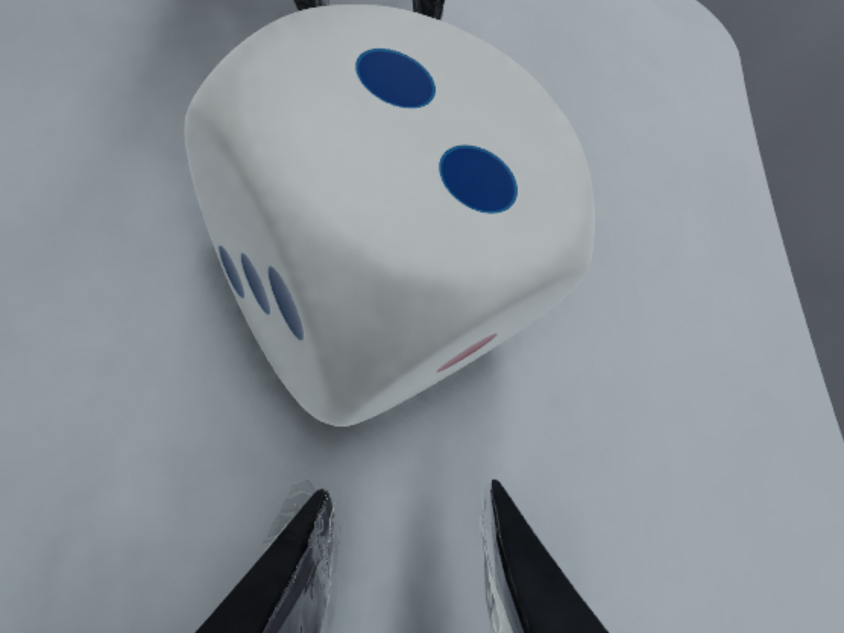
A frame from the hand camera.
Prompt: the depth at the white die, in centimeters? Roughly is fine. Just the number.
Response: 9

Prompt: Width across the white die, please. [centimeters] Roughly is fine. Just the number.
Response: 10

